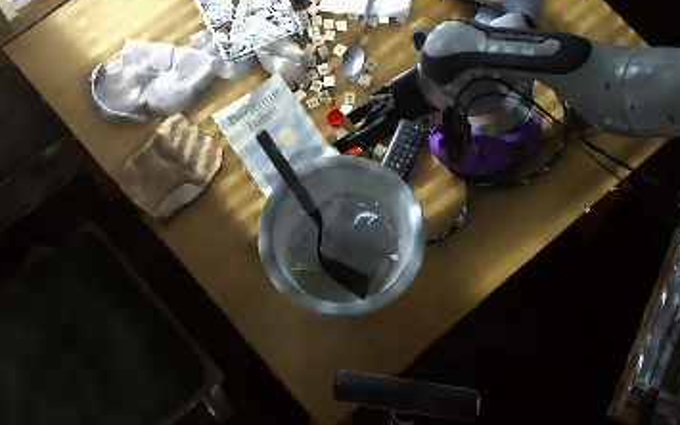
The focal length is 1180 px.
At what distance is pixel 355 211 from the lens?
78.60 inches

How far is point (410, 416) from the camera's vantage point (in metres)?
1.443

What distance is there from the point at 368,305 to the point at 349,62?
51.3 cm

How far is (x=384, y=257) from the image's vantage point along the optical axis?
1.999 meters

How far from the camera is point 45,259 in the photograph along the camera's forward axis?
7.494ft

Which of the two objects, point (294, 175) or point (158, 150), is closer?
point (294, 175)

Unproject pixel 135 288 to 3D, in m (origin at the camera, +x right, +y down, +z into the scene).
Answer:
(-0.391, 0.144, 2.270)

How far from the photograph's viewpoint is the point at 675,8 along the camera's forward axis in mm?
2999

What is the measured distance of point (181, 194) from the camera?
204.4 centimetres

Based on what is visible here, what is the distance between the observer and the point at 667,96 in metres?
1.346

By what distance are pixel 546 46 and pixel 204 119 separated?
821 millimetres

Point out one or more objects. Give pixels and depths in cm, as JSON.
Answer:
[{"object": "spatula", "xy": [351, 282], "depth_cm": 194.8}, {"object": "brown paper bag", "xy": [158, 180], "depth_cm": 205.5}, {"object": "large white container", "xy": [359, 173], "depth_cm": 191.8}, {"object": "crumpled white cloth", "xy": [169, 92], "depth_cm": 209.0}, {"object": "chair seat cushion", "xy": [87, 401], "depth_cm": 219.5}, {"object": "white metal napkin holder", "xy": [246, 8], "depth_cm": 212.2}]

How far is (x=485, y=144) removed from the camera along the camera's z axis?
6.676 feet

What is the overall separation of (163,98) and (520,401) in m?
1.133

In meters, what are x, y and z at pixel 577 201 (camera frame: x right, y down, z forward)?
(0.417, -0.019, 2.060)

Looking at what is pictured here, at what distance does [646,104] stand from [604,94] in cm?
5.9

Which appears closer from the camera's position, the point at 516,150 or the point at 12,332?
the point at 516,150

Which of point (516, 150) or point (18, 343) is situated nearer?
point (516, 150)
